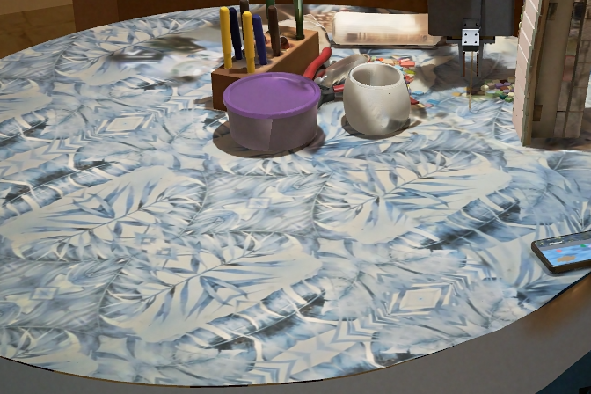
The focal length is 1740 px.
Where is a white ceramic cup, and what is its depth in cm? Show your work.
Location: (384, 89)
Opposite edges: (342, 98), (409, 98)
Apparent span = 409 - 342 = 67 px
True span ≈ 10.3 cm
Distance from the camera = focal length * true span / apparent span = 1740 * 10.3 / 67 = 267.5 cm
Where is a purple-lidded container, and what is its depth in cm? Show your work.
Location: (301, 130)
Opposite edges: (230, 130), (316, 126)
Apparent span = sqrt((316 - 230)^2 + (130 - 126)^2) = 86 px
True span ≈ 13.3 cm
Distance from the camera = focal length * true span / apparent span = 1740 * 13.3 / 86 = 269.1 cm
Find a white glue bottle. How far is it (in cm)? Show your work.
Location: (374, 24)
Opposite edges: (386, 14), (386, 44)
Apparent span = 44 - 14 = 30 px
True span ≈ 5.2 cm
Distance from the camera = focal length * true span / apparent span = 1740 * 5.2 / 30 = 301.6 cm
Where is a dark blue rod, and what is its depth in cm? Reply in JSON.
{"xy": [258, 23], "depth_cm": 271.5}
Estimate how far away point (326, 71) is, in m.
2.830
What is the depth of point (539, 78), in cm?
260.4
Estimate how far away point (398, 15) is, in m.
2.971
